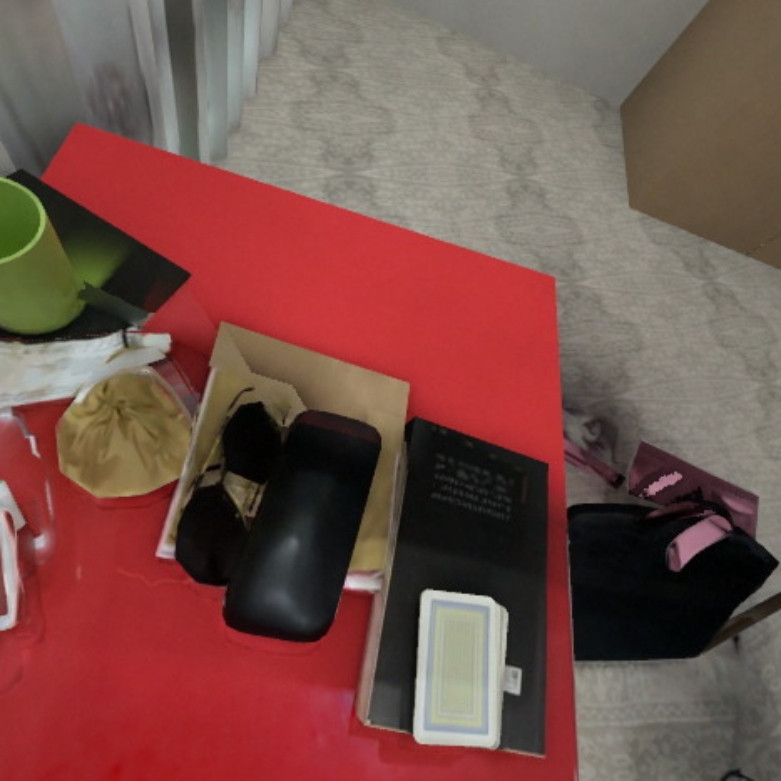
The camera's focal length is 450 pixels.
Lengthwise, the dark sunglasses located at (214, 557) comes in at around 0.130 m.
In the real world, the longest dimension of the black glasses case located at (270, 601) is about 0.152 m.
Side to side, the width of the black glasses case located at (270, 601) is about 0.072 m.
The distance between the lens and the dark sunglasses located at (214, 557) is 0.304 m.
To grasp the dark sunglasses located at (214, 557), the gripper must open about 0.043 m.
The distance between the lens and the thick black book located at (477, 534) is 0.369 m.
